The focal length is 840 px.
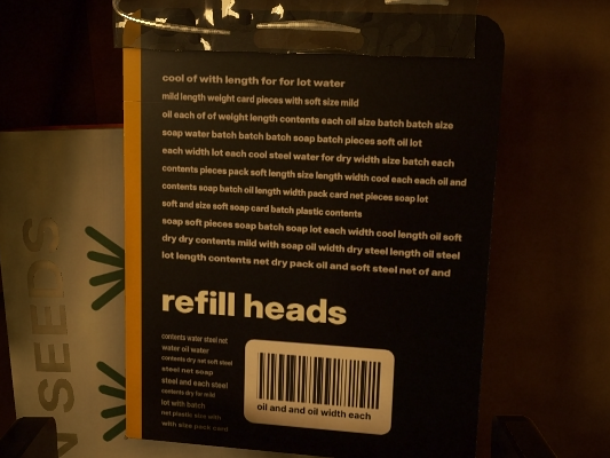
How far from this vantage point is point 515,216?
0.227 meters

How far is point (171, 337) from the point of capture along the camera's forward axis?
0.195 m

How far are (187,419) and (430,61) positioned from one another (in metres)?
0.099

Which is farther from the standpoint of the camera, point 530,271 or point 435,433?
point 530,271

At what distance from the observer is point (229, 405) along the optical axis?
195 mm

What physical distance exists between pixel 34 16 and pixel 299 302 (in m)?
0.108

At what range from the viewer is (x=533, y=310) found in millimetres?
230

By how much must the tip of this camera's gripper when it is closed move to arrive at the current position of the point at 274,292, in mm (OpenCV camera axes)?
(-1, -30, 9)

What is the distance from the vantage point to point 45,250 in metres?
0.219

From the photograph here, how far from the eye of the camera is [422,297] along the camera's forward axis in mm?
184

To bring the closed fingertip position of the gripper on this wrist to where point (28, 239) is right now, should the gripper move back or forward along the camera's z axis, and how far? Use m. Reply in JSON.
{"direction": "forward", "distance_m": 0.039}

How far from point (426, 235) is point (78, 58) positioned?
0.124 meters

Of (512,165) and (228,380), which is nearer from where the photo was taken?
(228,380)

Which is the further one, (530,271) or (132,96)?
(530,271)

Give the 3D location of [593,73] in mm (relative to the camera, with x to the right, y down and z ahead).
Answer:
(75, -40, 216)

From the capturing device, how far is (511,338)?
0.764 ft

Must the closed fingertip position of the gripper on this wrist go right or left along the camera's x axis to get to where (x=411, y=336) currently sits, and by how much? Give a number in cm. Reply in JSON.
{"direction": "right", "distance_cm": 2.9}

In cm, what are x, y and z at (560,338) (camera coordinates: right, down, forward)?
(7.0, 3.0, 23.0)

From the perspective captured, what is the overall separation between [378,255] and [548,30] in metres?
0.081

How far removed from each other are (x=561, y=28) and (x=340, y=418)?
0.114 meters

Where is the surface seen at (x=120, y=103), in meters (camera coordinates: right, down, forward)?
(-0.054, -0.037, 0.246)

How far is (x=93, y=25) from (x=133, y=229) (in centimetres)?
8.1

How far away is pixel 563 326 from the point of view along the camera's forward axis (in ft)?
0.752

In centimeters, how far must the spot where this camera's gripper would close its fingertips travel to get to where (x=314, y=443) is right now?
1.6

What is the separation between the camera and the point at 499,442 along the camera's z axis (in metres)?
0.159
